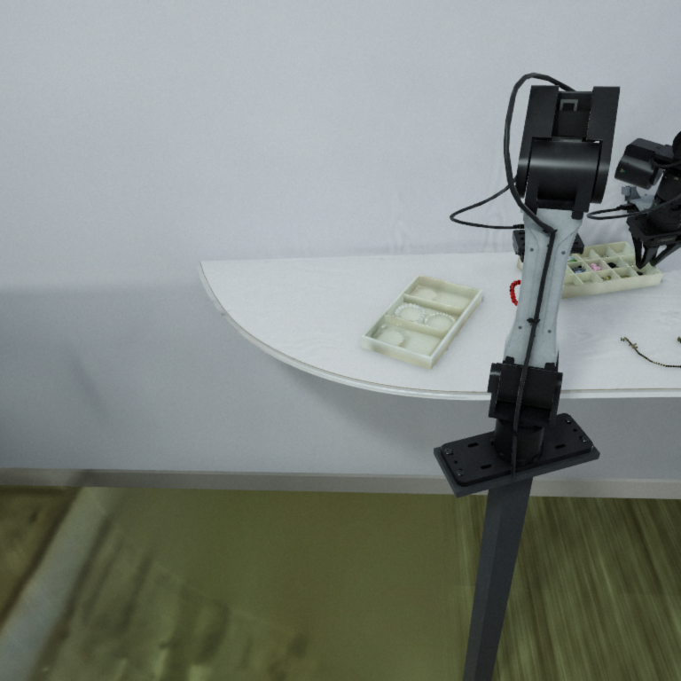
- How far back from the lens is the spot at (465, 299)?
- 111.9 centimeters
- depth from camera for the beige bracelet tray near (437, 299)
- 112.6 centimeters
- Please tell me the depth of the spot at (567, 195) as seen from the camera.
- 62.0 centimeters
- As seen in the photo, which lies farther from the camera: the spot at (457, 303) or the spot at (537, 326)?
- the spot at (457, 303)
